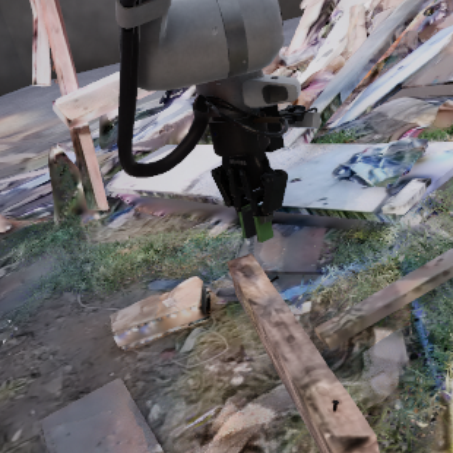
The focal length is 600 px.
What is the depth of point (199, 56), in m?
0.629
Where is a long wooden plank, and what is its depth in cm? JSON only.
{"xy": [433, 276], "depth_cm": 68.3}
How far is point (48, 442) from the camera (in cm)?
67.1
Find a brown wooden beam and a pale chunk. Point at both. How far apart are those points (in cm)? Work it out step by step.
Brown wooden beam: at (348, 424), depth ≈ 49.4 cm
Pale chunk: at (148, 311), depth ≈ 83.7 cm
Difference in the image plane ≈ 18.8 cm
Depth difference = 83.7 - 49.4 = 34.3 cm
Straight-line distance = √(difference in the image plane² + depth difference²) = √(18.8² + 34.3²) = 39.1 cm
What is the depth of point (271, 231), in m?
0.817
